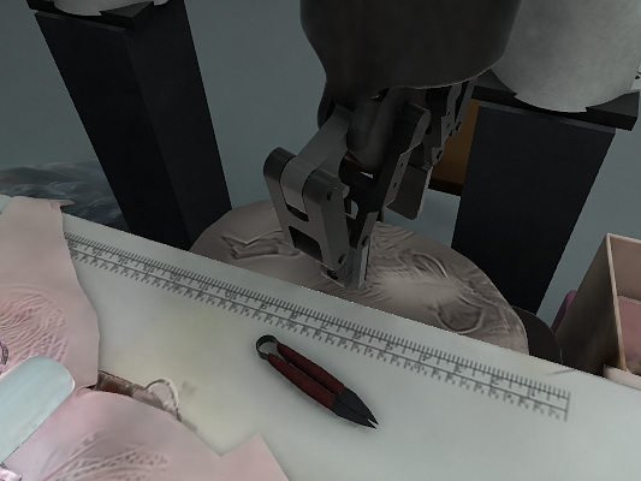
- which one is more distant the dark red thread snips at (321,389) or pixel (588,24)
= pixel (588,24)
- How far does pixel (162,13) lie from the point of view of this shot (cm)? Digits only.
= 79.4
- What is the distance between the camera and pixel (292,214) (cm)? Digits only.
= 20.6
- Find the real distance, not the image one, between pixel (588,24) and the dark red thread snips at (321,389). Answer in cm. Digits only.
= 41.1
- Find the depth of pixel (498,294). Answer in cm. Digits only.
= 58.7
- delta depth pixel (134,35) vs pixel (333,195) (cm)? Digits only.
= 56.7
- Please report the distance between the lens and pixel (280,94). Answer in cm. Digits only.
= 194.8
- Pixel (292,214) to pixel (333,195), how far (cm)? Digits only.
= 2.5
